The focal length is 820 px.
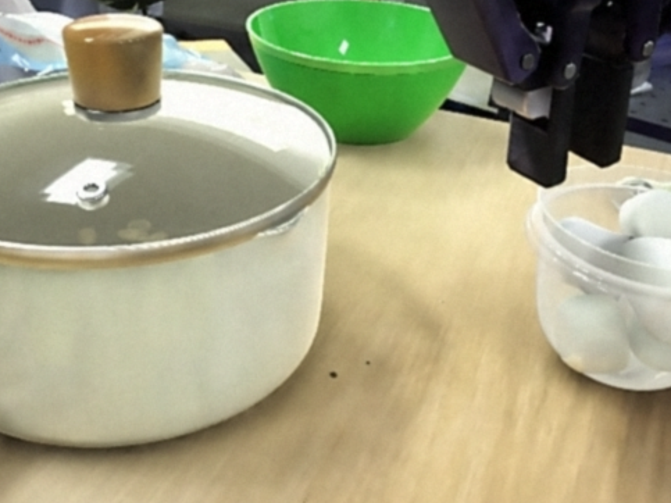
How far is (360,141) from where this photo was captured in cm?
53.4

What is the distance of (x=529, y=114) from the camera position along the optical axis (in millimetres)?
252

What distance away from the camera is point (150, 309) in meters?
0.268

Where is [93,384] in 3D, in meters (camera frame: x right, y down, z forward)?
(-0.079, 0.042, 0.279)

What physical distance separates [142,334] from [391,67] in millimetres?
264

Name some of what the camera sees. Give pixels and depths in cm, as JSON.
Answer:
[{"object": "white pot", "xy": [216, 321], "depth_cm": 28.2}]

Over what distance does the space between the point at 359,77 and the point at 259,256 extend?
23.1 centimetres

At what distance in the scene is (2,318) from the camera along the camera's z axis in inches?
10.56

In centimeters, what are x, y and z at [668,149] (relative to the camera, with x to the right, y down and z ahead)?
(25.8, -7.9, 63.0)

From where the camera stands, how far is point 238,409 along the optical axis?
310 millimetres

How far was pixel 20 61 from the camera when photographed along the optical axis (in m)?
0.445

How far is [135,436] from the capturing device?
0.294 metres

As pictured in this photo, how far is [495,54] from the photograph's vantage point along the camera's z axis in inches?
8.91

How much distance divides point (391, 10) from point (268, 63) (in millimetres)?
142

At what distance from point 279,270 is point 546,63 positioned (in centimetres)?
11.6
